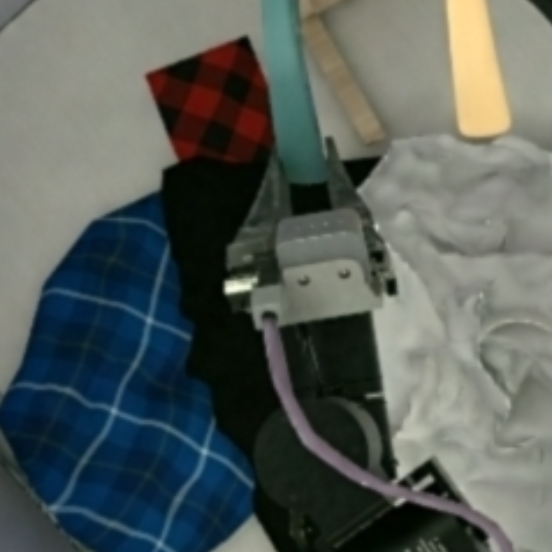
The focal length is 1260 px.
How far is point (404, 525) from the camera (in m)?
0.676
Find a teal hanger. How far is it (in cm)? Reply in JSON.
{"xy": [281, 89], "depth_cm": 70.9}
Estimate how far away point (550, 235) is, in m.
1.080
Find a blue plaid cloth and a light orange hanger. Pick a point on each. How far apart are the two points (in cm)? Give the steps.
Blue plaid cloth: pixel (131, 504), depth ≈ 112.7 cm
Light orange hanger: pixel (488, 103), depth ≈ 67.4 cm
Difference in the image plane ≈ 40.3 cm
Depth difference = 112.7 - 67.4 = 45.3 cm
Total distance = √(difference in the image plane² + depth difference²) = √(40.3² + 45.3²) = 60.6 cm
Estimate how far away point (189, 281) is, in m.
1.133
